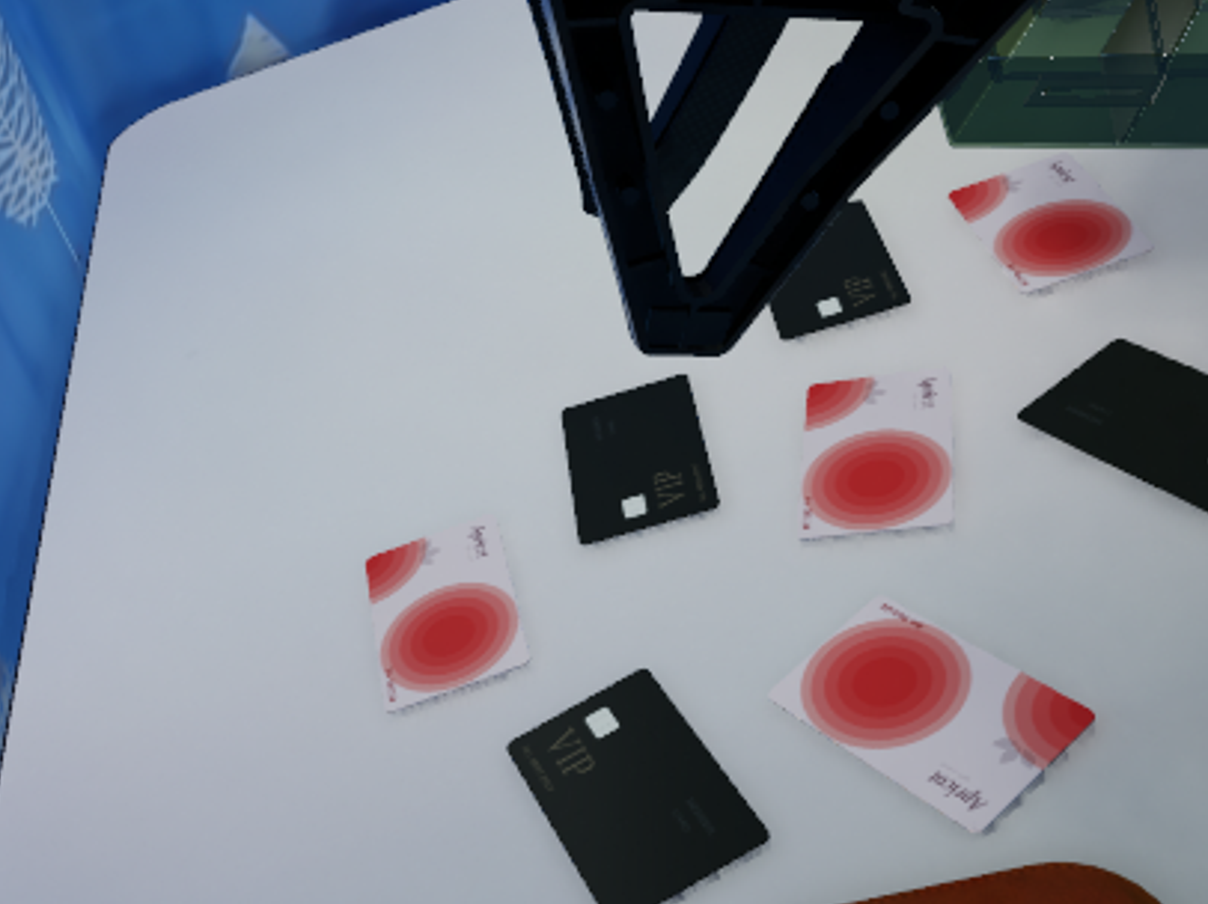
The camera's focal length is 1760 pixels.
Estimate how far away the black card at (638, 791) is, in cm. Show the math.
Real size ≈ 5.4 cm
Edge pixels: (559, 838), (708, 750)
Size in the image = sqrt((708 - 559)^2 + (838 - 750)^2) = 173 px
Distance from the camera = focal length * real size / size in the image = 1760 * 5.4 / 173 = 54.9 cm
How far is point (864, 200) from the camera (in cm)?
78.6
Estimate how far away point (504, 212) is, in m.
0.887
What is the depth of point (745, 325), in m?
0.261
